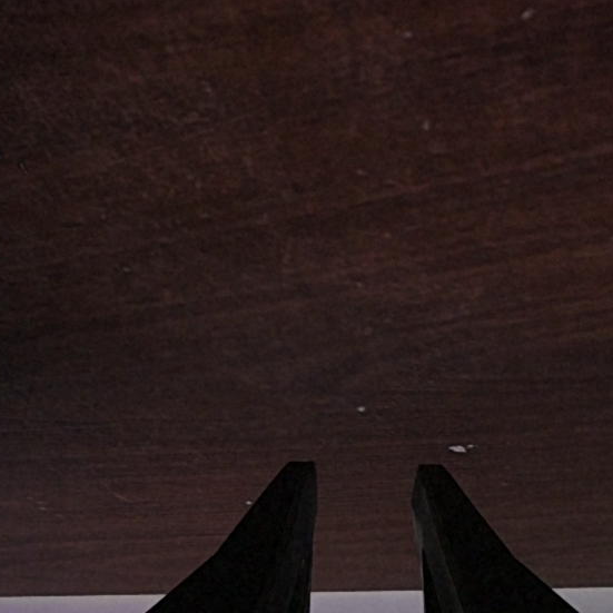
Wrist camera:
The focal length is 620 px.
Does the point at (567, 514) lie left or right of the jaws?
Right
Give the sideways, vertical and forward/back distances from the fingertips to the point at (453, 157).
2.8 cm right, then 4.0 cm up, then 10.2 cm forward
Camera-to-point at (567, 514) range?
About 34.1 cm
